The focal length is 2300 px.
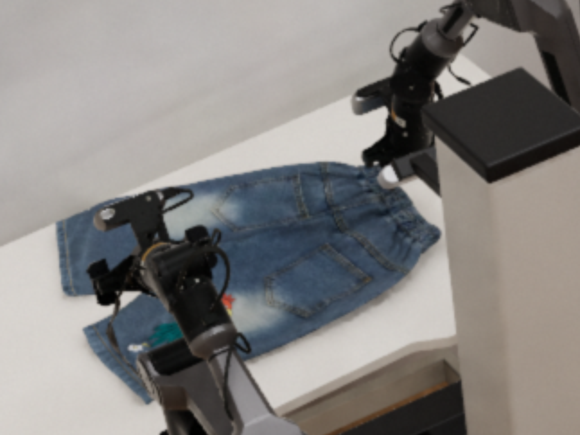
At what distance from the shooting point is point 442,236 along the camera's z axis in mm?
3330

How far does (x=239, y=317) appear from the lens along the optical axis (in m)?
3.230

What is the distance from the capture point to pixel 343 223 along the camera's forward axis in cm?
334.7

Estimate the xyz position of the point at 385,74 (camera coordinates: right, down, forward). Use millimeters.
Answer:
(154, -231, 3731)

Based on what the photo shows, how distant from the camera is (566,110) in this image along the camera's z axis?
240.8 centimetres

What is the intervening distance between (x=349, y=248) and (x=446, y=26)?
44.3 cm

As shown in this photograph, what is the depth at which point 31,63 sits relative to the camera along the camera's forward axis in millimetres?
3378

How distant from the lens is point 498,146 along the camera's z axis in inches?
93.39

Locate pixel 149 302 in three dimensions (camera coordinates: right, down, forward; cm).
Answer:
(-20.0, 12.1, 327.1)

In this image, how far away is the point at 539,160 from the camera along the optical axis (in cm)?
237.6

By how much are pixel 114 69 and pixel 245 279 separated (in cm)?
40.5

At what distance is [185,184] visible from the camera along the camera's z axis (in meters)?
3.519

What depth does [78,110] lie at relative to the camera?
11.350 ft

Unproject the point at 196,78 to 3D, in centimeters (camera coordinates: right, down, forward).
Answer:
(-14.4, -21.4, 354.3)
